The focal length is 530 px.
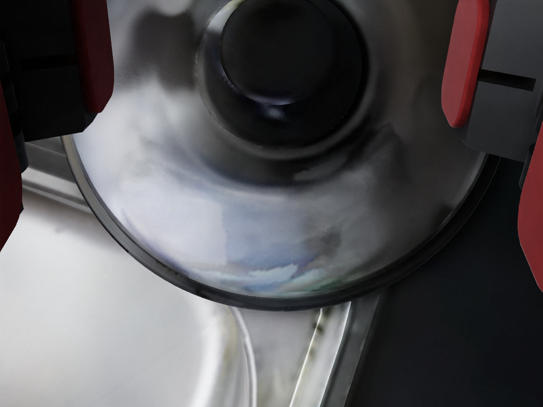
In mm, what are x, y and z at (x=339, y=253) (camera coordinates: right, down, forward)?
(27, 20, 209)

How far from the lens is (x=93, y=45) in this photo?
13.6cm

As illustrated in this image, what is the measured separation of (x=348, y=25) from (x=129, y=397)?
0.324m

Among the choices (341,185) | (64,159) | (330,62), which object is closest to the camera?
(330,62)

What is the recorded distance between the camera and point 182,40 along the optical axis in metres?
0.210

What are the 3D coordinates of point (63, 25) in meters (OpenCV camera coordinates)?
(-0.049, -0.042, 0.124)

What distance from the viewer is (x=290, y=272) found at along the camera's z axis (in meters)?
0.210

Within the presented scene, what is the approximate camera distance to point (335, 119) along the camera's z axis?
203mm

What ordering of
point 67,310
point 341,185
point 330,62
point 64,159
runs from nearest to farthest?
point 330,62 < point 341,185 < point 64,159 < point 67,310

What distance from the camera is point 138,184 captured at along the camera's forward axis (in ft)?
0.698

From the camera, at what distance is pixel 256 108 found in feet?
0.665

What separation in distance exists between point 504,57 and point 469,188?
0.316ft

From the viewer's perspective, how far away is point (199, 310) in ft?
1.310

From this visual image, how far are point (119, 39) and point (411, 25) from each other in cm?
11.8

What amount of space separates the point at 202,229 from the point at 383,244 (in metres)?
0.072

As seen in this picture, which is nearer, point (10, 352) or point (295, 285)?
point (295, 285)

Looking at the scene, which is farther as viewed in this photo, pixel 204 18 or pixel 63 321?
pixel 63 321

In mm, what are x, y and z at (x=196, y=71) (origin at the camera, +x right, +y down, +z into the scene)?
(-30, -52, 208)

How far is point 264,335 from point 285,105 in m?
0.104

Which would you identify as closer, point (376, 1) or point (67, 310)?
point (376, 1)

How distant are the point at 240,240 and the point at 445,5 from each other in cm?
12.5

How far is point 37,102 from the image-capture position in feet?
0.422

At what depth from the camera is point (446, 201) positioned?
210 mm
